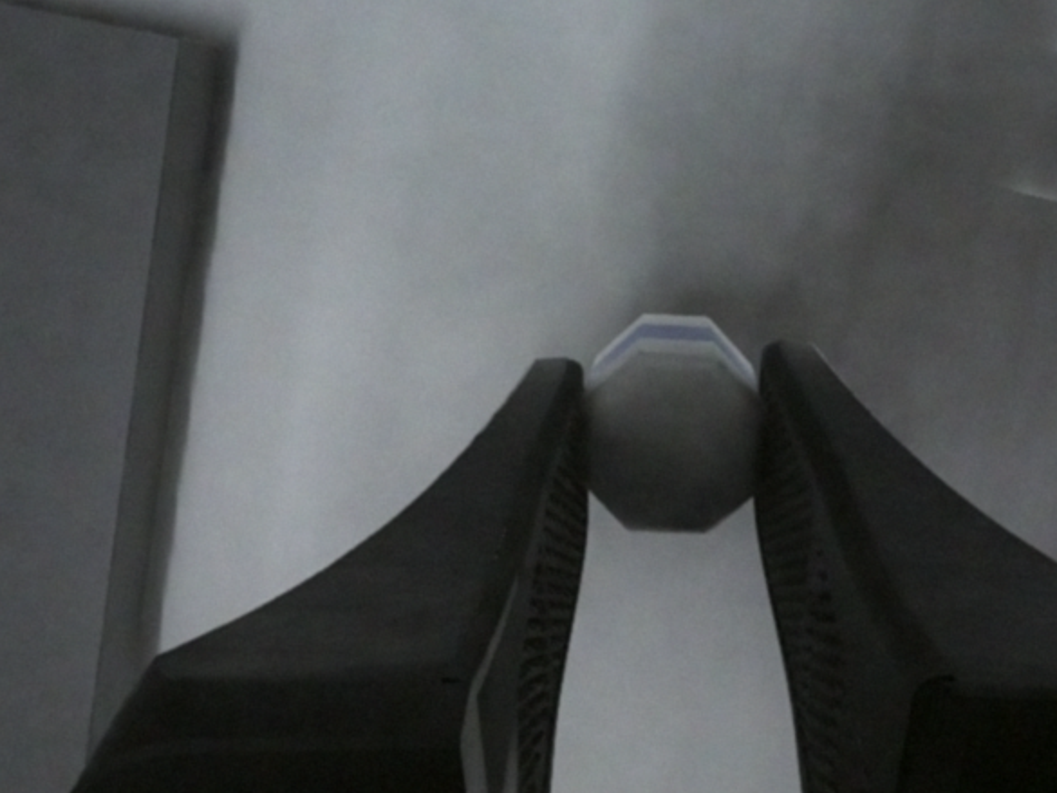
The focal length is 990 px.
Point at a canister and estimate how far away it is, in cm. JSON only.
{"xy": [651, 439], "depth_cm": 11.3}
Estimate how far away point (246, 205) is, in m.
0.163
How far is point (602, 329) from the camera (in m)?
0.165
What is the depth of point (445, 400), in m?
0.167
